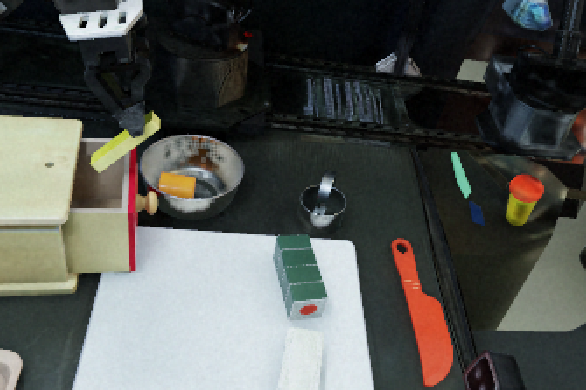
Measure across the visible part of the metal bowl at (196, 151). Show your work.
Physical size ≈ 11.8 cm
Opposite edges: (143, 177), (242, 177)
Size in pixels = 242 - 143 = 99 px
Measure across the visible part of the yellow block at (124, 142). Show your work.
Physical size ≈ 7.8 cm
Opposite edges: (92, 166), (159, 117)
Size in pixels = sqrt((159 - 92)^2 + (166 - 117)^2) = 83 px
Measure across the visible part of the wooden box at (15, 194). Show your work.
Physical size ≈ 18.1 cm
Opposite edges: (15, 117), (15, 295)
Size in pixels = 295 - 117 = 178 px
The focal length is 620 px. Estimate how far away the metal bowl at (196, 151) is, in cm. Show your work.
Depth = focal length * physical size / size in pixels = 620 * 11.8 / 99 = 73.9 cm
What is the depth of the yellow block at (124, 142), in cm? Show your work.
Depth = focal length * physical size / size in pixels = 620 * 7.8 / 83 = 58.3 cm
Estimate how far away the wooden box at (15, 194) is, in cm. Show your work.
Depth = focal length * physical size / size in pixels = 620 * 18.1 / 178 = 63.0 cm
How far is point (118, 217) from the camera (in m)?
0.598
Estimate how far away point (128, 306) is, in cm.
62.5
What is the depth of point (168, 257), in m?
0.681
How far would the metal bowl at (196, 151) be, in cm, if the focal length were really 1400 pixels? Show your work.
Depth = focal length * physical size / size in pixels = 1400 * 11.8 / 99 = 166.9 cm
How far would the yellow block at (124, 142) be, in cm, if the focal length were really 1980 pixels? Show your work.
Depth = focal length * physical size / size in pixels = 1980 * 7.8 / 83 = 186.1 cm
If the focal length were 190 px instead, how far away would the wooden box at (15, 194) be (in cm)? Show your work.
Depth = focal length * physical size / size in pixels = 190 * 18.1 / 178 = 19.3 cm
